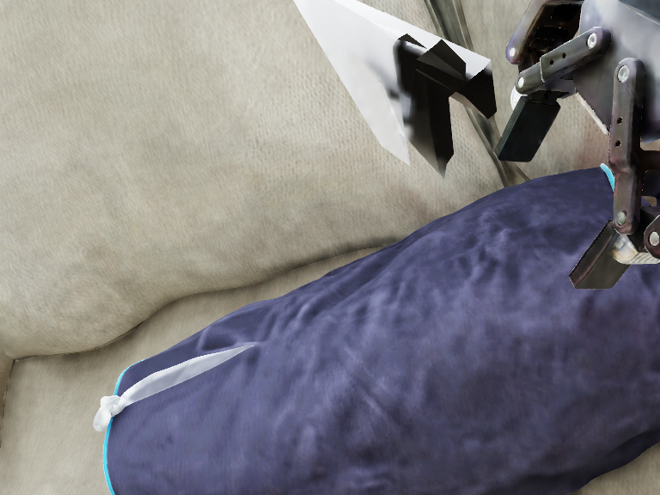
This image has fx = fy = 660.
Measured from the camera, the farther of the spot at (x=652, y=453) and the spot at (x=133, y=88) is the spot at (x=133, y=88).
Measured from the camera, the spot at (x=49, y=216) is 58 centimeters away.
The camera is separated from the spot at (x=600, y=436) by 39 centimeters.
